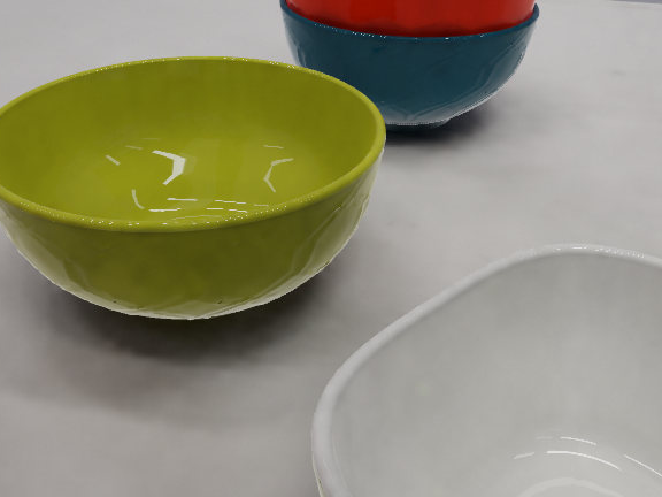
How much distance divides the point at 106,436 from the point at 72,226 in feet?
0.174

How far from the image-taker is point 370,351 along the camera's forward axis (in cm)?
13.1

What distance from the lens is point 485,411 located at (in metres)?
0.158

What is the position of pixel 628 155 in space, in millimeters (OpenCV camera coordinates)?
(128, -40, 310)

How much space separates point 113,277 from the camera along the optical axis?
0.169m

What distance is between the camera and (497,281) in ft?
0.510

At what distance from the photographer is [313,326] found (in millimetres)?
211

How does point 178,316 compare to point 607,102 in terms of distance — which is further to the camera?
point 607,102

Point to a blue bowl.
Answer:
[466, 71]

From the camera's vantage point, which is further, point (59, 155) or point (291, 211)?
point (59, 155)

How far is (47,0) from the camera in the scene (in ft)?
1.642

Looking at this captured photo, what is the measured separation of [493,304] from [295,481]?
0.061 m

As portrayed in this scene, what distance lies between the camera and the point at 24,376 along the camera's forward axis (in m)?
0.191

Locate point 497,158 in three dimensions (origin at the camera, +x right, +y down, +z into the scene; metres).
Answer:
(0.071, -0.038, 0.306)

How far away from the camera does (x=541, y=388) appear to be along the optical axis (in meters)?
0.166

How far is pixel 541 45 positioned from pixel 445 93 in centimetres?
17.7

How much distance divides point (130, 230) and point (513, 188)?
0.173 metres

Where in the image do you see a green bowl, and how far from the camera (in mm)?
[244,189], 253 mm

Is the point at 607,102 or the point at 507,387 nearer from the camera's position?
the point at 507,387
